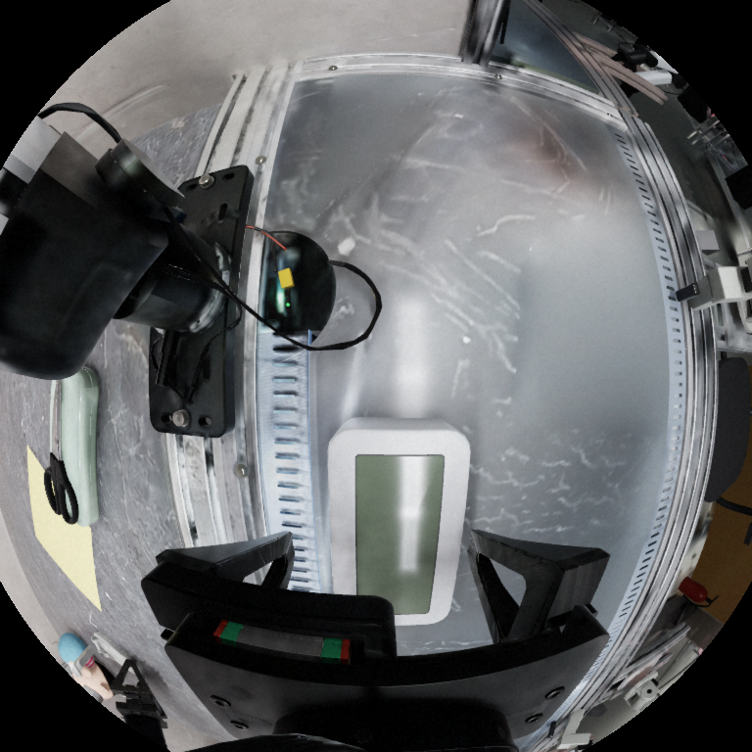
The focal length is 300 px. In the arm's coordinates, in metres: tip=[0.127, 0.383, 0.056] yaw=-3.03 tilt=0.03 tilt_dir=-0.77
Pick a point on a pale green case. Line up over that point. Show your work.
Pale green case: at (81, 452)
Where the gripper would land: (382, 538)
Error right in the image ≈ -0.287 m
Error up in the image ≈ 0.014 m
Image right, in the arm's axes = (cos(yaw), sin(yaw)) = (cos(-3.03), sin(-3.03)) = (-0.994, -0.111)
Image up, in the arm's axes = (-sin(yaw), cos(yaw)) = (0.111, -0.994)
Move = error right × image right + error up × image up = -0.287 × (-0.994, -0.111) + 0.014 × (0.111, -0.994) = (0.287, 0.018) m
Target = tip + move = (0.127, 0.383) + (0.287, 0.018) = (0.414, 0.401) m
Distance to move = √(0.287² + 0.018²) = 0.288 m
Already lined up (within 0.02 m)? 0.288 ≥ 0.02, so no
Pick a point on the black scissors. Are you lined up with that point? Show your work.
Black scissors: at (57, 472)
Where the gripper would land: (382, 538)
Error right in the image ≈ -0.330 m
Error up in the image ≈ -0.011 m, ignoring height (the point only appears above the landing spot because of the viewpoint)
Image right, in the arm's axes = (cos(yaw), sin(yaw)) = (cos(-3.03), sin(-3.03)) = (-0.994, -0.111)
Image up, in the arm's axes = (-sin(yaw), cos(yaw)) = (0.111, -0.994)
Move = error right × image right + error up × image up = -0.330 × (-0.994, -0.111) + (-0.011) × (0.111, -0.994) = (0.327, 0.048) m
Target = tip + move = (0.127, 0.383) + (0.327, 0.048) = (0.454, 0.431) m
Distance to move = √(0.327² + 0.048²) = 0.331 m
Lined up (within 0.02 m)? 0.331 ≥ 0.02, so no
